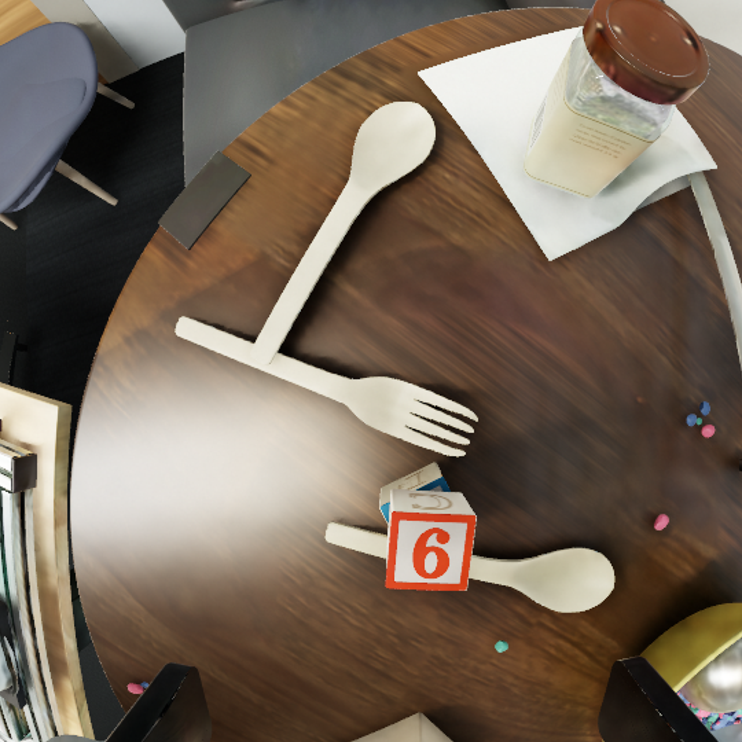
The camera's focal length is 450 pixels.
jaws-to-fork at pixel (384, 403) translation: 0.7 cm left, 5.4 cm up, 11.9 cm forward
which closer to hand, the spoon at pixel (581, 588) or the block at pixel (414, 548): the block
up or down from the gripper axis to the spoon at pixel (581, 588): down
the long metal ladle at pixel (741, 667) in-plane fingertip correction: 15.5 cm right, 6.6 cm down
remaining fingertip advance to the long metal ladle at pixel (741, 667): 4.4 cm
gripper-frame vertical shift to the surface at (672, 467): 1.7 cm up
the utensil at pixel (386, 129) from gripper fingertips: 22.5 cm
